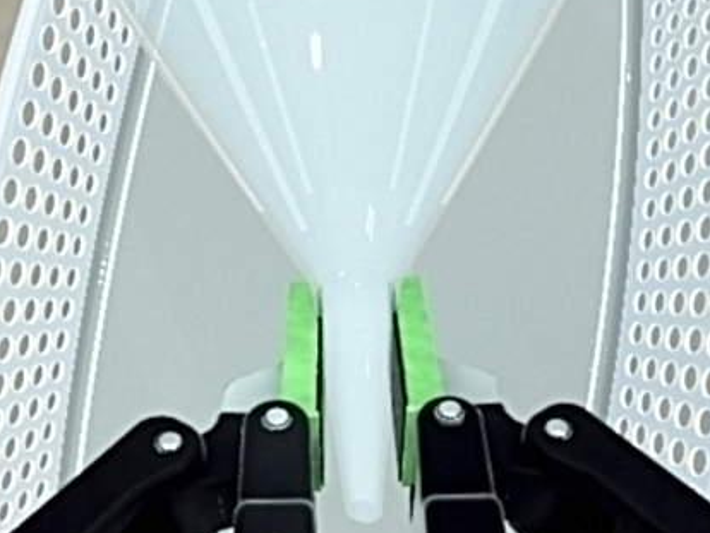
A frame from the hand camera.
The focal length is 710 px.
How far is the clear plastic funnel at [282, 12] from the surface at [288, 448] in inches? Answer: approx. 2.8 in
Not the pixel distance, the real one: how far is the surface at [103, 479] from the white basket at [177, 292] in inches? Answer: approx. 5.5 in
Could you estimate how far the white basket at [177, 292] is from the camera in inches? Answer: approx. 9.6 in
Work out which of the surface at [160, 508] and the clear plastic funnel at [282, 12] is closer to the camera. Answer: the clear plastic funnel at [282, 12]
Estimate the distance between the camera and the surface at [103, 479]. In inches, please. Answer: approx. 4.3 in
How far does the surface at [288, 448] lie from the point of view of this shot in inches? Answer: approx. 4.6 in
